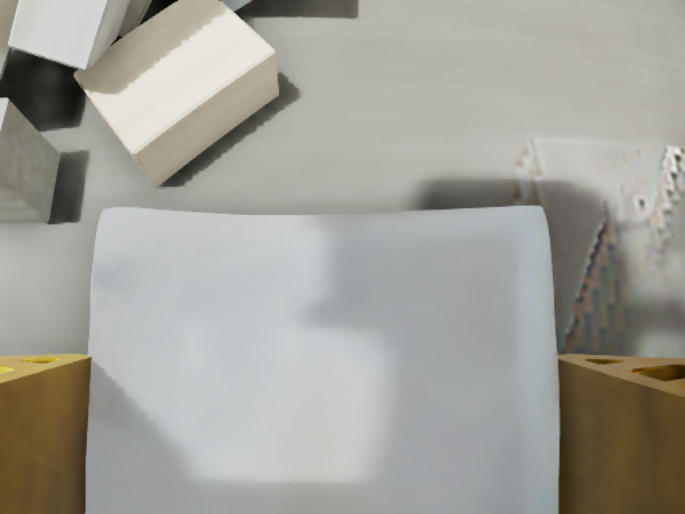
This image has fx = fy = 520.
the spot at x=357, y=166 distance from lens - 11.2cm.
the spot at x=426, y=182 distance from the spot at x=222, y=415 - 6.4cm.
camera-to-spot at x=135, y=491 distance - 7.9cm.
